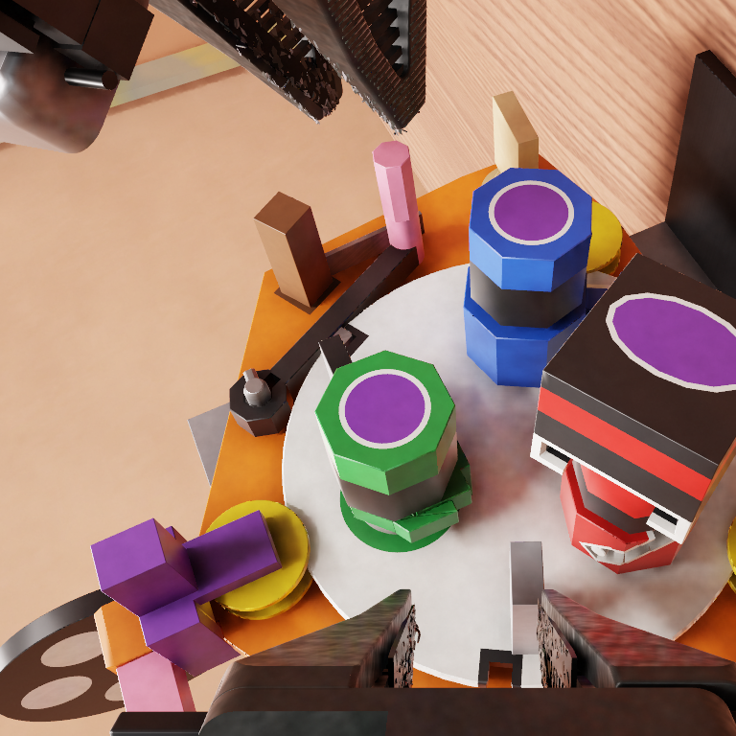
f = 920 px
To point directly at the brown rectangular block located at (285, 218), which way does the arm need to shift in the wrist camera view, upward or downward?

up

How much more must the gripper move forward for its fingers to be level with the green black octagonal cylinder located at (409, 468)?

3.7 cm

Along the line the hand is pointing, how far ahead of the fingertips does the blue cylinder located at (548, 243) lie?

7.1 cm

Which way must you shift to be aligned with the blue cylinder located at (548, 243): left or right?

right

Is the brown rectangular block located at (285, 218) further left than the gripper is?

yes

